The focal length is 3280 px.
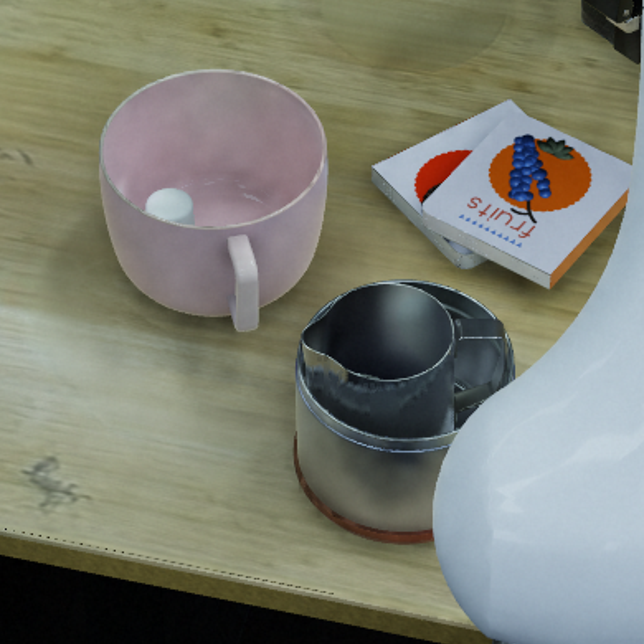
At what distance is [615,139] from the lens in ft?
6.353

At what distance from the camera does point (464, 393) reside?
1.731 meters

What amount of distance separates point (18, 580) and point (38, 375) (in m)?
0.879

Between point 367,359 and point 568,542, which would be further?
point 367,359

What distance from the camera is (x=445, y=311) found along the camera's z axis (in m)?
1.694

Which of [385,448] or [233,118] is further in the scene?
[233,118]

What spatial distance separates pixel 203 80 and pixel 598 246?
0.804ft

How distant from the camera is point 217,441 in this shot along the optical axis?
70.01 inches

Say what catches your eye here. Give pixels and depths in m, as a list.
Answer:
- pink container [261,151]: 1.880 m
- white book [534,212]: 1.857 m

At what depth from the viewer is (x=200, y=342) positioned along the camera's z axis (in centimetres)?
182.7

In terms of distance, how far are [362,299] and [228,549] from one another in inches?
5.90

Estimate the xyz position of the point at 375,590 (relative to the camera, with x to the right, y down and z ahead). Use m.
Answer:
(0.028, 0.140, 1.710)

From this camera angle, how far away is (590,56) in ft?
6.512

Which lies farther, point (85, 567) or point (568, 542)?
point (85, 567)

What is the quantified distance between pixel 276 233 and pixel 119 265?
12.7 cm

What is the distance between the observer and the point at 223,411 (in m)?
1.793

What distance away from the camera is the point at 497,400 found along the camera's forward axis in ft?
4.027

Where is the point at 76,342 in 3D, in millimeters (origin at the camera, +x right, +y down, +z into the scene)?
(-137, 12, 1827)
